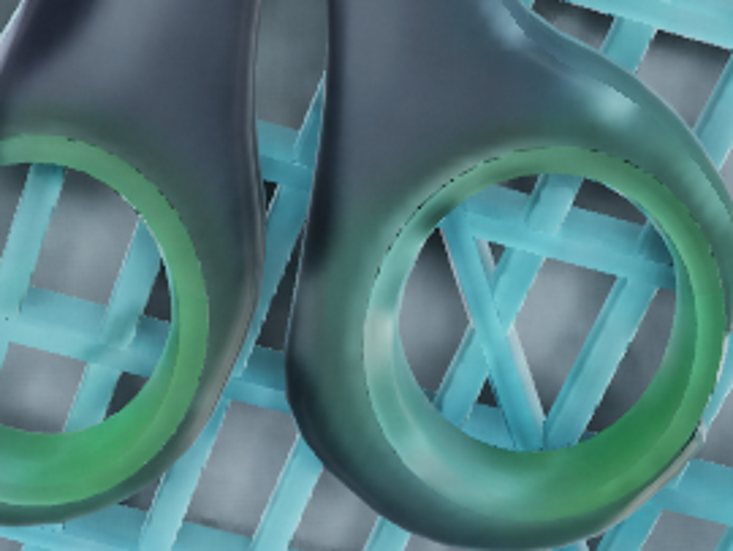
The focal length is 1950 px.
<question>Tell me if the scissors @ (131, 17) is beyond 50 mm from the camera. Write 1 for yes and 0 for no.</question>
<answer>1</answer>
<question>distance camera the spot at (473, 476)</question>
<answer>140 mm</answer>
<question>Camera distance of the spot at (261, 291)?</question>
<answer>137 mm</answer>
<question>depth of the spot at (237, 96)</question>
<answer>122 mm</answer>
<question>How far is the spot at (313, 164) from where the picture was taken?</question>
<answer>132 mm</answer>
<question>what depth is the spot at (528, 109) at</question>
<answer>123 mm</answer>
<question>Looking at this photo, what's the depth of the spot at (348, 80)?</question>
<answer>122 mm</answer>
